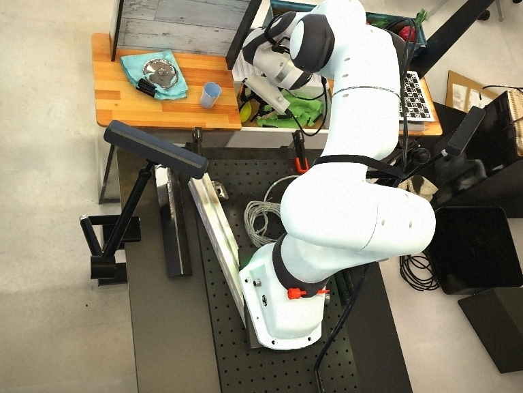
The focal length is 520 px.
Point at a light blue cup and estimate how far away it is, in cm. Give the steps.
Location: (208, 99)
Opposite edges: (203, 107), (215, 83)
Size in pixels = sqrt((215 - 203)^2 + (107 - 83)^2) = 27 px
Physical size: about 7.5 cm
Depth = focal length * physical size / size in pixels = 520 * 7.5 / 27 = 144.4 cm
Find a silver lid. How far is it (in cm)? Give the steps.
Location: (159, 76)
Opposite edges: (144, 65), (178, 80)
Size in pixels = sqrt((178 - 144)^2 + (80 - 65)^2) = 37 px
Physical size: about 9.9 cm
Depth = focal length * physical size / size in pixels = 520 * 9.9 / 37 = 139.1 cm
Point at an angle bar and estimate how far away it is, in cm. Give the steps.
Location: (173, 205)
Opposite edges: (160, 221), (185, 218)
Size in pixels = sqrt((185 - 160)^2 + (221 - 218)^2) = 25 px
Physical size: about 5.3 cm
Depth = focal length * physical size / size in pixels = 520 * 5.3 / 25 = 110.2 cm
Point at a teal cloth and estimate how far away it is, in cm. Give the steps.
Location: (158, 93)
Opposite edges: (129, 80), (181, 73)
Size in pixels = sqrt((181 - 129)^2 + (80 - 73)^2) = 52 px
Physical size: about 14.8 cm
Depth = focal length * physical size / size in pixels = 520 * 14.8 / 52 = 148.0 cm
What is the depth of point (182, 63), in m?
1.509
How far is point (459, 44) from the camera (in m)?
2.922
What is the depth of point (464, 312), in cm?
219.7
